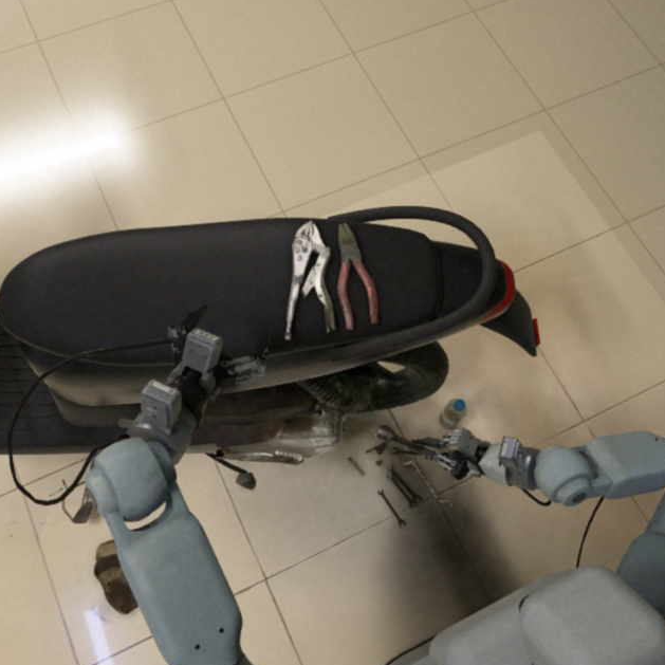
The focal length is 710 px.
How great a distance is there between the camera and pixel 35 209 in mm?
2249

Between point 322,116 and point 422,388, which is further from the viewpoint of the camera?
point 322,116

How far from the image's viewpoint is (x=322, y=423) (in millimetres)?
1637

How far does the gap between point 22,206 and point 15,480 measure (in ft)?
5.257

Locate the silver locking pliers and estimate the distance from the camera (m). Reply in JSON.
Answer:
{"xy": [316, 277], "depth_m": 1.234}

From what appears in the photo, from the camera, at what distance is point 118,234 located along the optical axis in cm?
134.8

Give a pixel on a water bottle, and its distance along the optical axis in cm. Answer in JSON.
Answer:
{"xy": [446, 423], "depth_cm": 196.4}

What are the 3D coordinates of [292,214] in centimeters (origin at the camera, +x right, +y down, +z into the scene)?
(-12.9, -38.0, 227.5)

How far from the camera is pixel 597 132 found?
2443 mm

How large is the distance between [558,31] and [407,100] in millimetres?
667

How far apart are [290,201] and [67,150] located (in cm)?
76.0

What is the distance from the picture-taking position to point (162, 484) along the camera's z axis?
2.707 feet

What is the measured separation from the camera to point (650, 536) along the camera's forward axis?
1.189m

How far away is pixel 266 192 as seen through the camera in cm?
230.3

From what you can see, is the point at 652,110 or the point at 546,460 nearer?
the point at 546,460

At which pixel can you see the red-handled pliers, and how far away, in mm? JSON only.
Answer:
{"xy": [347, 240], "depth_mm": 1256}

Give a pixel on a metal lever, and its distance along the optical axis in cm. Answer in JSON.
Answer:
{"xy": [244, 456], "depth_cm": 165.0}

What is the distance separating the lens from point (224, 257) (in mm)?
1292

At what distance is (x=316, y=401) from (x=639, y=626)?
0.930 meters

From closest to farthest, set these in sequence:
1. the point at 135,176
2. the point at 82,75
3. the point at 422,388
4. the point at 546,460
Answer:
the point at 546,460, the point at 422,388, the point at 135,176, the point at 82,75

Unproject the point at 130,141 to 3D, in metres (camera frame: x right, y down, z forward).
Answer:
(-0.672, -0.637, 2.363)
